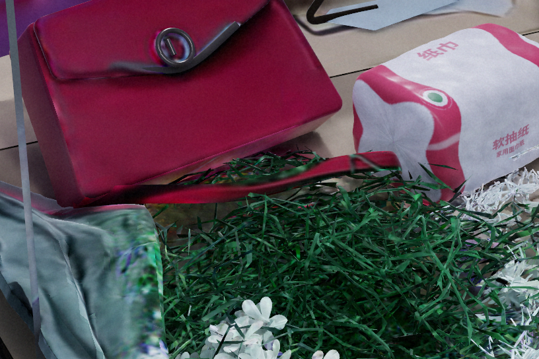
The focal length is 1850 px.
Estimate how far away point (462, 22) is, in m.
1.597
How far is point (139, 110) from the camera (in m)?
1.321
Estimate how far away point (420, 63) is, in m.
1.349
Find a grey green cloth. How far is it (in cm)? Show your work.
Pixel: (93, 307)
Endpoints: (39, 338), (163, 315)
Size in pixels = √((163 - 39)² + (338 - 315)²) = 126 px
Real size ≈ 7.9 cm
Depth = focal length × real size / size in pixels = 1850 × 7.9 / 126 = 116.0 cm
